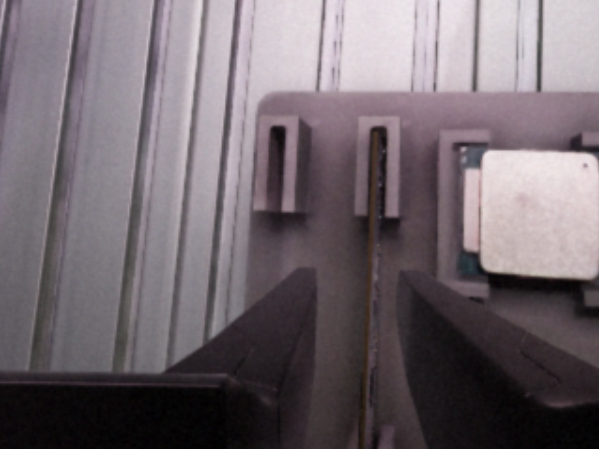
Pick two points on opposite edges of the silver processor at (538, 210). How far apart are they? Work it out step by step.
Actual size ≈ 4.3 cm
Endpoints: (536, 279), (541, 150)
Size in pixels = √((541 - 536)² + (279 - 150)²) = 129 px
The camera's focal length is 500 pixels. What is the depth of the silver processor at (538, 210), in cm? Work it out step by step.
Distance from the camera = focal length × actual size / size in pixels = 500 × 4.3 / 129 = 16.7 cm
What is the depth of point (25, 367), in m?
0.22
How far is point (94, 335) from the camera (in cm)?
21.7
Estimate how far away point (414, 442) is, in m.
0.18
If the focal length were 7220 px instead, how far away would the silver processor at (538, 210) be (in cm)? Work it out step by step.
Distance from the camera = focal length × actual size / size in pixels = 7220 × 4.3 / 129 = 240.7 cm
